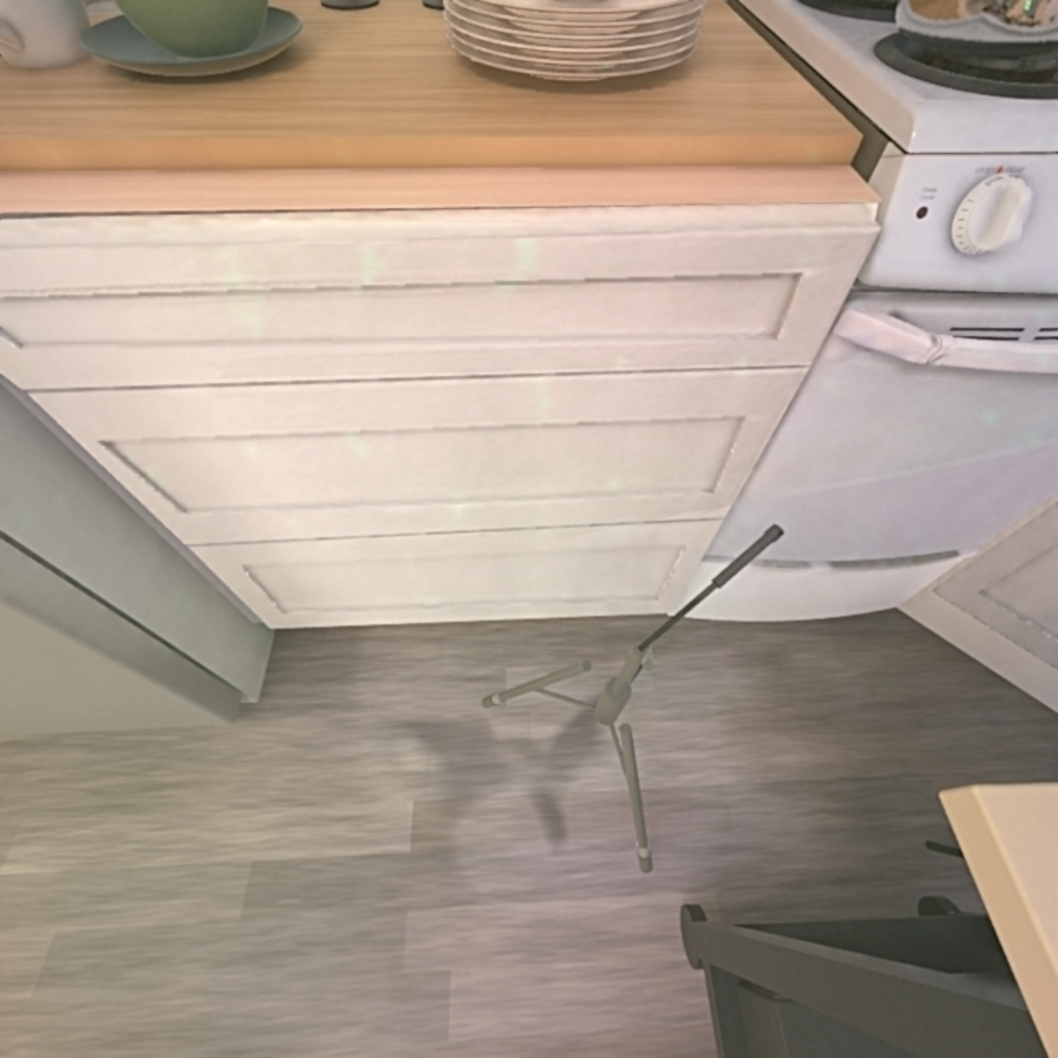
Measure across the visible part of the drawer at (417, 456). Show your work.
Real size ≈ 80.2 cm
Edge pixels: (103, 466), (765, 445)
Size in the image = √((765 − 103)² + (466 − 445)²) = 662 px
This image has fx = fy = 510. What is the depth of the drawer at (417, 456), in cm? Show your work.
Depth = focal length × real size ÷ size in the image = 510 × 80.2 ÷ 662 = 61.8 cm
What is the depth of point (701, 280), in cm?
46.2
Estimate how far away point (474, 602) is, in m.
0.976
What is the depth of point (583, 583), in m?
0.933
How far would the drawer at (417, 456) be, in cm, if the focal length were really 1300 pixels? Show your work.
Depth = focal length × real size ÷ size in the image = 1300 × 80.2 ÷ 662 = 157.5 cm
